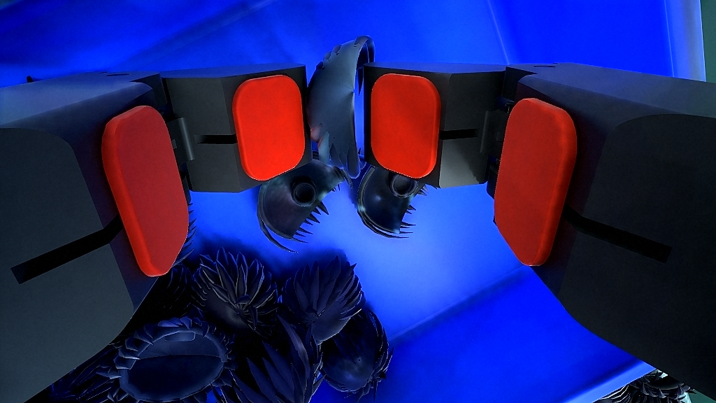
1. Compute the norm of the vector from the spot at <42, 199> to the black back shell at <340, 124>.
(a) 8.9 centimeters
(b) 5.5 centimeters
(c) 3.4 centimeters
(a) 8.9 centimeters
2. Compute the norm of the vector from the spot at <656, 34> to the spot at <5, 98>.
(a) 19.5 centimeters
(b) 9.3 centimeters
(a) 19.5 centimeters
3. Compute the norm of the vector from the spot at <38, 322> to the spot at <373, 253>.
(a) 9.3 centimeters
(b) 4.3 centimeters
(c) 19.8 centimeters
(c) 19.8 centimeters
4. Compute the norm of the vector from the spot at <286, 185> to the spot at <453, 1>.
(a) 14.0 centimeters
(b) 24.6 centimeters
(a) 14.0 centimeters
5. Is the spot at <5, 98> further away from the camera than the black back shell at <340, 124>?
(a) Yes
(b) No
(b) No
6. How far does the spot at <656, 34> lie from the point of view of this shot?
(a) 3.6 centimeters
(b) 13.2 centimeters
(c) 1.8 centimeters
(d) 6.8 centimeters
(b) 13.2 centimeters
